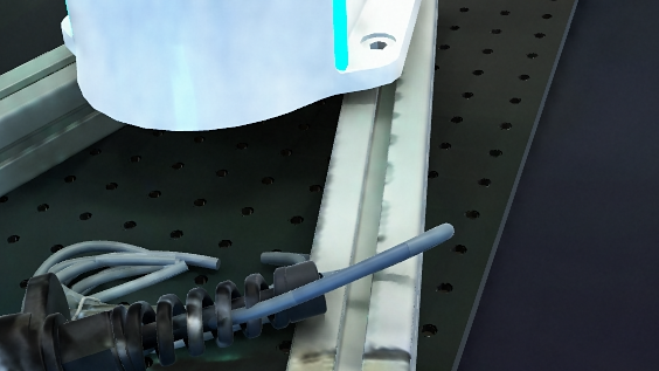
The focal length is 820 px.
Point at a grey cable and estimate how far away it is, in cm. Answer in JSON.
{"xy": [306, 294], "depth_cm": 25.7}
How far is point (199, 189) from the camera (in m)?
0.408
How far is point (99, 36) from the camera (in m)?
0.358
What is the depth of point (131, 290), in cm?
35.6
